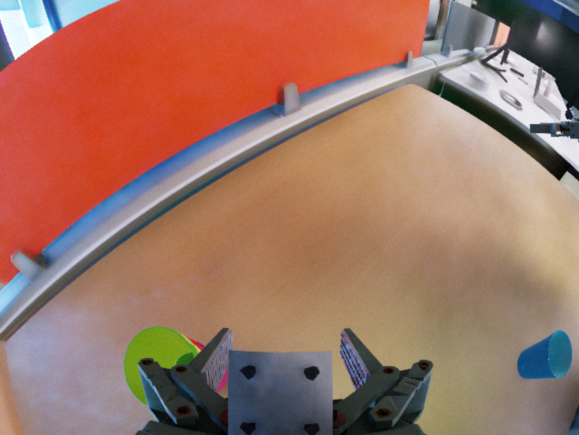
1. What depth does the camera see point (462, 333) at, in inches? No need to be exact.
Looks like 12 in.
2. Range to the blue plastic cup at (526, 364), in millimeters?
About 216 mm from the camera.
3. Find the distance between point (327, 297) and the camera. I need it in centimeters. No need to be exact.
Approximately 35 cm.
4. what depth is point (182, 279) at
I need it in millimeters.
About 372 mm.
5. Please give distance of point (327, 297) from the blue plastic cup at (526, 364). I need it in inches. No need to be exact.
approx 14 in
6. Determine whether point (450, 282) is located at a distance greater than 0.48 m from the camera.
No
